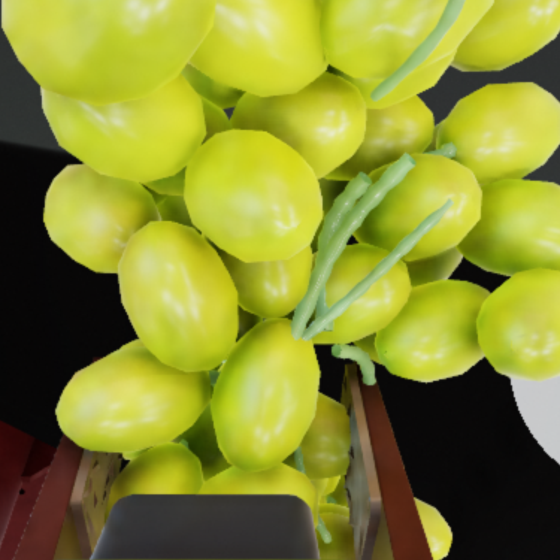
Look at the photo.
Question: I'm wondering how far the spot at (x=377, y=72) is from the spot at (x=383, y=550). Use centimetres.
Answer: 8.2

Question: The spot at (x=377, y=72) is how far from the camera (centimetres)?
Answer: 10.1

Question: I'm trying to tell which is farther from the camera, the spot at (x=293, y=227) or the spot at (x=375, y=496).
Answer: spot at (x=375, y=496)

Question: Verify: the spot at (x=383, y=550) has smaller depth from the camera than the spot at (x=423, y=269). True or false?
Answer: true

